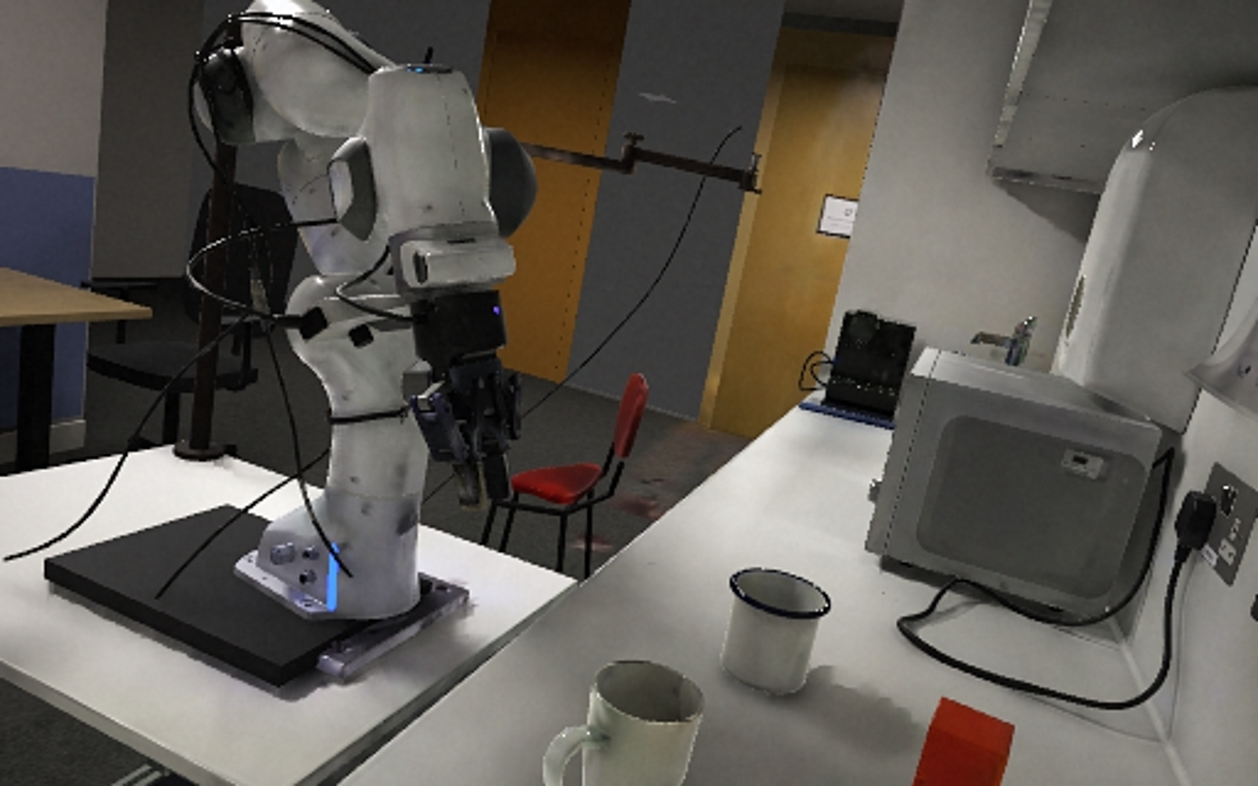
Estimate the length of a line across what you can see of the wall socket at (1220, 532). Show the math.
Real size ~ 8.5 cm
Edge pixels: (1210, 564), (1238, 479)
Size in the image = sqrt((1238 - 1210)**2 + (564 - 479)**2) = 89 px
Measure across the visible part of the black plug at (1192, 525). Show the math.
Real size ~ 7.4 cm
Edge pixels: (1181, 562), (1203, 494)
Size in the image = sqrt((1203 - 1181)**2 + (562 - 494)**2) = 71 px
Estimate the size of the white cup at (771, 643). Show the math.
Real size ~ 11.4 cm
Edge pixels: (763, 692), (783, 572)
Size in the image = sqrt((783 - 763)**2 + (692 - 572)**2) = 122 px
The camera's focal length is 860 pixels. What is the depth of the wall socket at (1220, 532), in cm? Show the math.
Depth = focal length * real size / size in the image = 860 * 8.5 / 89 = 82.1 cm
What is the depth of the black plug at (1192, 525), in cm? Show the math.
Depth = focal length * real size / size in the image = 860 * 7.4 / 71 = 89.6 cm
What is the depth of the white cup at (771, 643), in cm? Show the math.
Depth = focal length * real size / size in the image = 860 * 11.4 / 122 = 80.4 cm
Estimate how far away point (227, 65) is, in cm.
95.1
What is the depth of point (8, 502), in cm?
118.8
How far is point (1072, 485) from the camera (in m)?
1.02
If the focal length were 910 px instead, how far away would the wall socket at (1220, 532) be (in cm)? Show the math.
Depth = focal length * real size / size in the image = 910 * 8.5 / 89 = 86.9 cm
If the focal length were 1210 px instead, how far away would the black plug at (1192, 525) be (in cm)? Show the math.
Depth = focal length * real size / size in the image = 1210 * 7.4 / 71 = 126.1 cm
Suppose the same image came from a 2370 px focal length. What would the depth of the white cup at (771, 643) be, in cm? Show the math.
Depth = focal length * real size / size in the image = 2370 * 11.4 / 122 = 221.5 cm
